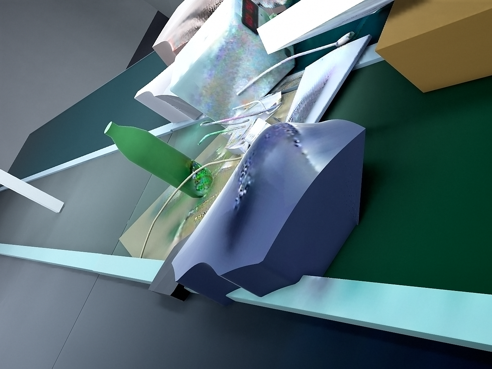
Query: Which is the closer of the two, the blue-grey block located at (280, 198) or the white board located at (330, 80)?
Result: blue-grey block
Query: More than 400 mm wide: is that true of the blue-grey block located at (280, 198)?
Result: Nope.
